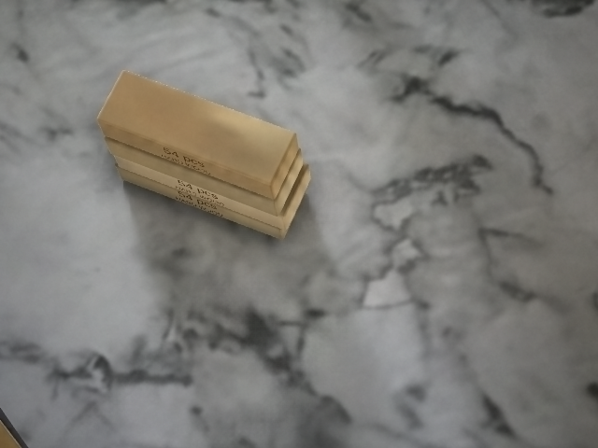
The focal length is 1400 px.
Give the 3D distance separating pixel (306,47) and pixel (118,189). In mm, please.
101
How far does the wooden block located at (149,125) lie from the point of view of this shot (mm)?
525
Report the depth value at pixel (118,189). In mm, please.
582
How far does the camera sit from pixel (441,283) (mm)?
557
